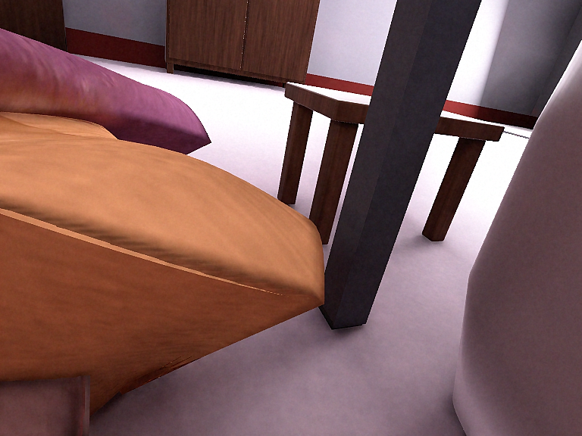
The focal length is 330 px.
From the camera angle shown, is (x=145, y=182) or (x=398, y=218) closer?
(x=145, y=182)

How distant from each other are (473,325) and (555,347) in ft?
0.247

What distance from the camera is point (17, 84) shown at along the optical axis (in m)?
0.201

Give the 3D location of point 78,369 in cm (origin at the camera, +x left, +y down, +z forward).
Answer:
(10.6, 7.5, 16.4)

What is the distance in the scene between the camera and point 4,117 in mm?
192

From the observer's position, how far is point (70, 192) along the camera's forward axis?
9.9cm

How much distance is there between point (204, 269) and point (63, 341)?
8.0 cm

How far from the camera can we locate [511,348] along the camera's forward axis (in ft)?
0.670

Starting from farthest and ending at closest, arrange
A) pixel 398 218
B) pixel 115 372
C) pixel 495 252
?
pixel 398 218, pixel 495 252, pixel 115 372

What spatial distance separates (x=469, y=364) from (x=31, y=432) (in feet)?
0.905

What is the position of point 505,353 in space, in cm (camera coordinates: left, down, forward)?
(-13.7, 8.6, 21.1)

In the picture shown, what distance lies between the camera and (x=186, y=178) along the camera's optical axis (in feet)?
0.468

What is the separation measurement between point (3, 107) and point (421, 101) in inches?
11.17

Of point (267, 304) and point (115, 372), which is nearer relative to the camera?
point (267, 304)

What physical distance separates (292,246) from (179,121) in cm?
29.0

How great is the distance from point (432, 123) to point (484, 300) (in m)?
0.143

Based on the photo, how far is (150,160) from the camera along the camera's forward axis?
0.142m

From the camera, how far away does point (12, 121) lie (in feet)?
0.623

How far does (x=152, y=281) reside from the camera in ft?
0.345

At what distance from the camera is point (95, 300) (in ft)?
0.376

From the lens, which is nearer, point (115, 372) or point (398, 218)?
point (115, 372)

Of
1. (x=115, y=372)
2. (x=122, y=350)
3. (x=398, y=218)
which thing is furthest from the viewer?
(x=398, y=218)

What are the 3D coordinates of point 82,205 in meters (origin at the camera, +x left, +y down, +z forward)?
(0.061, -0.004, 0.096)
